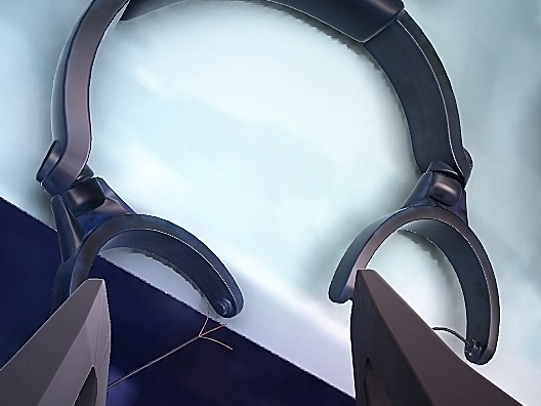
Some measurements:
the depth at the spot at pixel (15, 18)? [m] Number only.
0.268

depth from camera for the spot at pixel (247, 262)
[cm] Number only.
28.5

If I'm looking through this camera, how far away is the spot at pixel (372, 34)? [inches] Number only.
12.4

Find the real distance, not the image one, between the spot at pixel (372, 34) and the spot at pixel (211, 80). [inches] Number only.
2.8

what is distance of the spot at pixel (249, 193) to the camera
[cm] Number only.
29.2

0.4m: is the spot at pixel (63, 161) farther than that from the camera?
no

